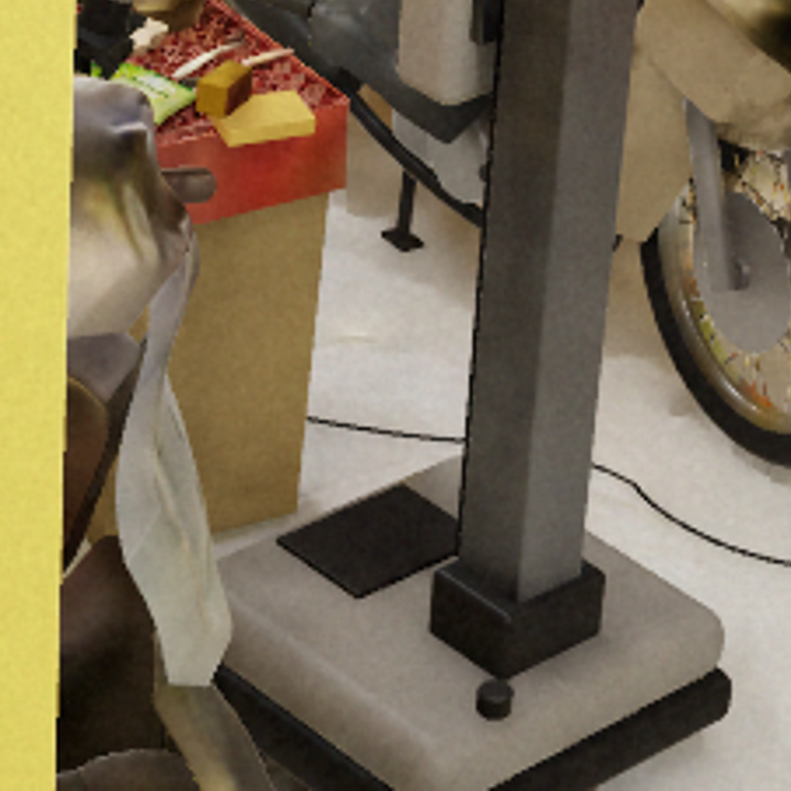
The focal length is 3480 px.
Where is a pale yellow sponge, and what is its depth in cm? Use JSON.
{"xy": [267, 120], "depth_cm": 405.9}
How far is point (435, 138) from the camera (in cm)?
488.4
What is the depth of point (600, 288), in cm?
374.3
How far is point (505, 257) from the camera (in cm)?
370.8
